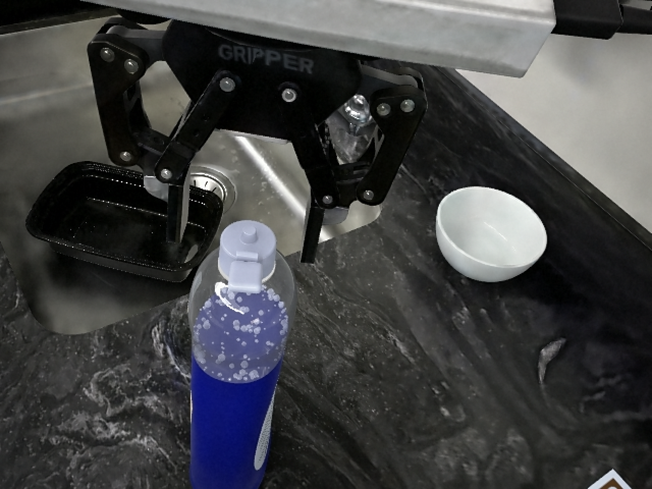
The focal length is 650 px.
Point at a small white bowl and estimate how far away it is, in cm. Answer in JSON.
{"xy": [504, 231], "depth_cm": 73.8}
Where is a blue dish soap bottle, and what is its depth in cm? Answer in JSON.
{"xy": [253, 354], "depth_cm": 35.6}
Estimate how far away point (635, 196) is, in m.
0.641
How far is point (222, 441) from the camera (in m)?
0.403
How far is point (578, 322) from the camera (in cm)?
68.6
